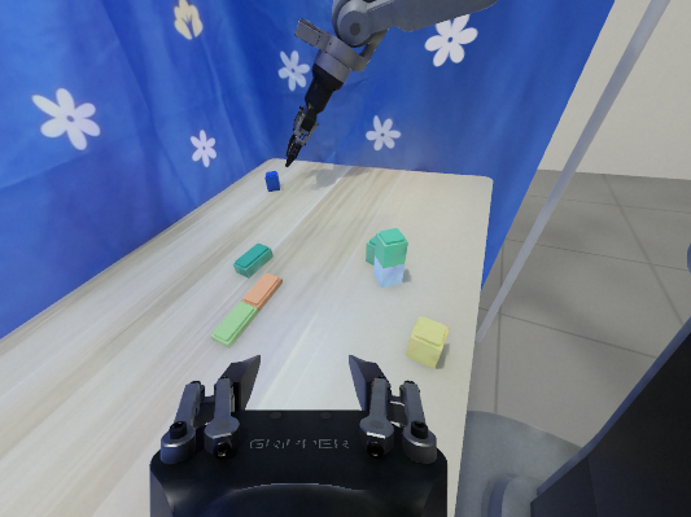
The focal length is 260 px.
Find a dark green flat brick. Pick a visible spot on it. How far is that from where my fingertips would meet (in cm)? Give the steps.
Where the fingertips would meet: at (304, 356), depth ≈ 19.8 cm
Dark green flat brick: at (262, 252), depth ≈ 44.4 cm
Ahead = object depth - fingertip depth = 44.4 - 19.8 = 24.6 cm
Right of the fingertips ≈ -7.6 cm
Down from the fingertips ≈ -8.6 cm
Straight-line distance = √(ahead² + right² + down²) = √(24.6² + (-7.6)² + (-8.6)²) = 27.1 cm
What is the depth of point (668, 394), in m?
0.203
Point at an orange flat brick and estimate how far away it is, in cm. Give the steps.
Location: (267, 287)
Edge pixels: (251, 305), (274, 276)
Span in the image = √((274 - 251)² + (305 - 276)²) = 37 px
Real span ≈ 5.9 cm
Distance from the camera = focal length · real span / span in the image = 260 · 5.9 / 37 = 41.5 cm
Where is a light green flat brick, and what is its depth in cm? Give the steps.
Location: (240, 323)
Edge pixels: (219, 343), (250, 305)
Span in the image = √((250 - 219)² + (343 - 305)²) = 49 px
Real span ≈ 6.2 cm
Distance from the camera = focal length · real span / span in the image = 260 · 6.2 / 49 = 32.9 cm
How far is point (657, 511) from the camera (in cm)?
20.0
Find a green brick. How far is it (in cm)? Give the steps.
Location: (386, 245)
Edge pixels: (391, 228), (391, 266)
Span in the image = 266 - 228 = 38 px
Real span ≈ 5.2 cm
Distance from the camera = focal length · real span / span in the image = 260 · 5.2 / 38 = 35.6 cm
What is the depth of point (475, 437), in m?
0.615
